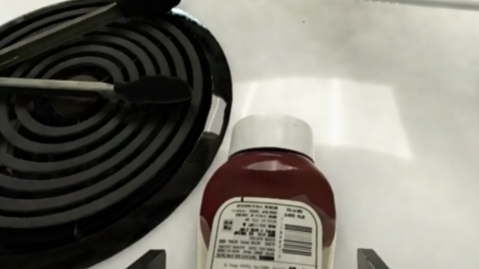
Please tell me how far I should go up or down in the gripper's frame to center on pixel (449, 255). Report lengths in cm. It's 1.2cm down.
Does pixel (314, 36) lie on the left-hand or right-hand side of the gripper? Pretty sure it's right.
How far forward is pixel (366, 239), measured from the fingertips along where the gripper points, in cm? 4.9cm in the pointing direction.
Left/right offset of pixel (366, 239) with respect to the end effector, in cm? From here, 6.3cm right.
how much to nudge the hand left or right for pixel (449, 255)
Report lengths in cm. Should be 11.2cm right.
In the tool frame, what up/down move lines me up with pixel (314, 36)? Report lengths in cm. Move the gripper 15.0cm up.
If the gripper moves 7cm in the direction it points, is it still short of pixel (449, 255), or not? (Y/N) N
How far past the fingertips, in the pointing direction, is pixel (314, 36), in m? About 0.118m.
